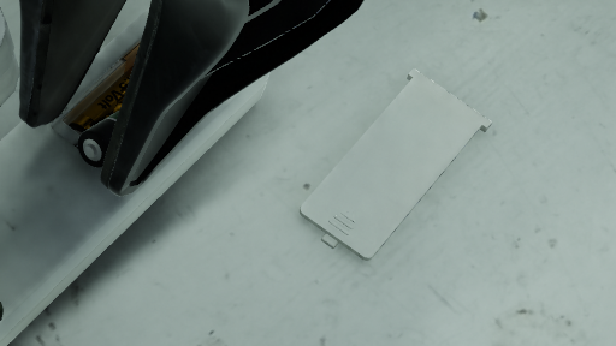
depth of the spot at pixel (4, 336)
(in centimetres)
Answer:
49.4 centimeters.
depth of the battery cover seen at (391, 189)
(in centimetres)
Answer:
54.9 centimeters.
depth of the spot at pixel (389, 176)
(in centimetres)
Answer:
55.1 centimeters.
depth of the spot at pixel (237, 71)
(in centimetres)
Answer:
48.7 centimeters.
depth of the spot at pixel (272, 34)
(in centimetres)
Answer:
46.2 centimeters.
